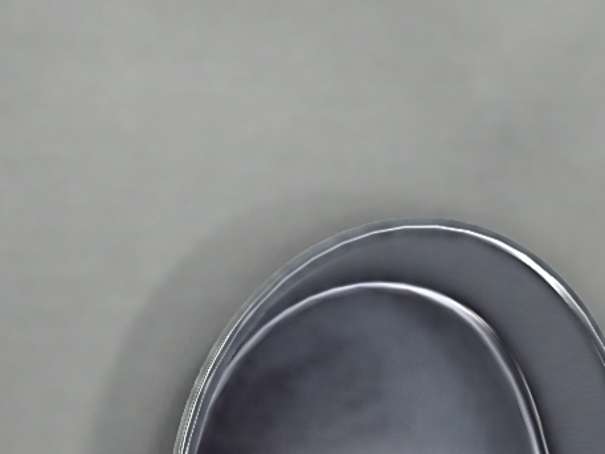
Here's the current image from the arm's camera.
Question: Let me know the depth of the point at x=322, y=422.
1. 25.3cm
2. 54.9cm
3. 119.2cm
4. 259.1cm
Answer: 1. 25.3cm

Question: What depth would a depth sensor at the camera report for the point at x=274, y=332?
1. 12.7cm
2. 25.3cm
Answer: 2. 25.3cm

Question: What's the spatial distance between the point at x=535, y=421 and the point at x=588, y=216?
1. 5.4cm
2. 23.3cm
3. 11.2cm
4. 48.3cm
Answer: 1. 5.4cm

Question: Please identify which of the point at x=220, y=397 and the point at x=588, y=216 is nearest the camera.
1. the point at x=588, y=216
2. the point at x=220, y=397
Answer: 2. the point at x=220, y=397

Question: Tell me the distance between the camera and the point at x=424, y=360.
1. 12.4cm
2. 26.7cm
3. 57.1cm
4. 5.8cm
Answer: 2. 26.7cm

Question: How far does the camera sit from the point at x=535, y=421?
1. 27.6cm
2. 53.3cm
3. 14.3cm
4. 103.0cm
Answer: 1. 27.6cm

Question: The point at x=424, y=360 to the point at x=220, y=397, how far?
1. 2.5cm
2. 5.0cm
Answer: 2. 5.0cm

